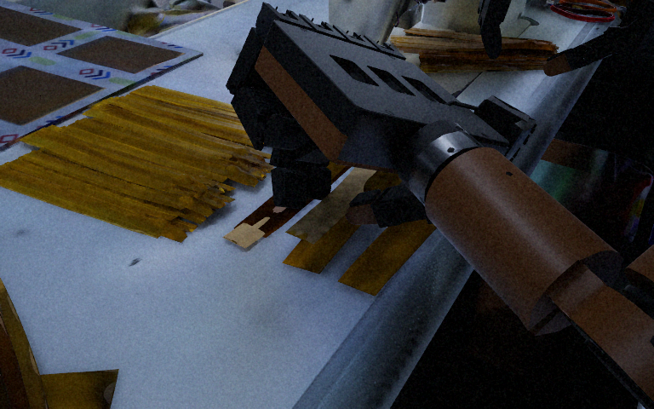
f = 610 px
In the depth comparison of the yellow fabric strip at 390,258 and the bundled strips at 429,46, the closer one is the yellow fabric strip.
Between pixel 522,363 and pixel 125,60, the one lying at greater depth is pixel 522,363.
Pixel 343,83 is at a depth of 0.328 metres.
